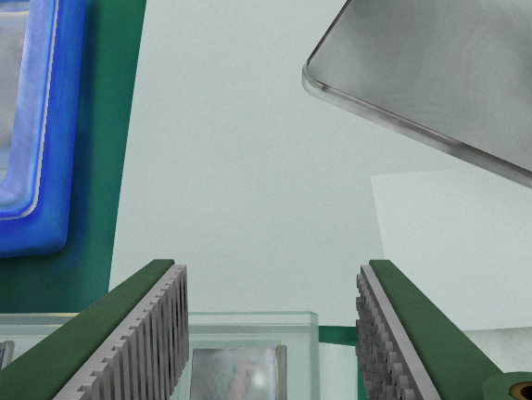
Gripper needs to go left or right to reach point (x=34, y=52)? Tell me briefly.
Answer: left
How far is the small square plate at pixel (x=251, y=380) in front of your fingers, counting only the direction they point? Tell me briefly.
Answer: Still 3.4cm.
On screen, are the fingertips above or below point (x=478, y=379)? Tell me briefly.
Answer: The fingertips appear above point (x=478, y=379) in the image.
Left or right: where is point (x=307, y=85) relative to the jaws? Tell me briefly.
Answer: For point (x=307, y=85), it's right.
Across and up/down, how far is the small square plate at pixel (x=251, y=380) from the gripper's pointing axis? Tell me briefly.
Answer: It's 0.7cm left and 3.2cm down.
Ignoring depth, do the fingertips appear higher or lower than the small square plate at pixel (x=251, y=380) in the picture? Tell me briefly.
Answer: The fingertips are higher in the picture.
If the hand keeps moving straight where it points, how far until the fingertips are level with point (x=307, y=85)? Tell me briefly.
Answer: 12.8cm in the pointing direction.
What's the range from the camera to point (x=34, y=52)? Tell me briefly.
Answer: Its depth is about 20.8cm.
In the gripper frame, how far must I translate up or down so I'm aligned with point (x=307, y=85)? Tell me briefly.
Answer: Go 5.8cm up.
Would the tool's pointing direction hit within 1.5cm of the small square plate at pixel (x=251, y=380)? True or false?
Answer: False.
